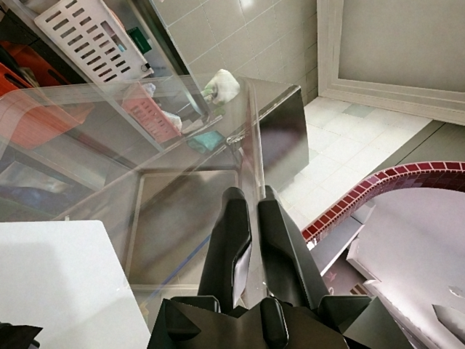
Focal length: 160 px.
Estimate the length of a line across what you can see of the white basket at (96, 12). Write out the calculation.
Real size ≈ 19.4 cm
Opposite edges: (72, 61), (120, 26)
Size in the image = √((120 - 72)² + (61 - 26)²) = 59 px
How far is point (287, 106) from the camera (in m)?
0.78
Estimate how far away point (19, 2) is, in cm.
45.6
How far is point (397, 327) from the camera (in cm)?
2.2
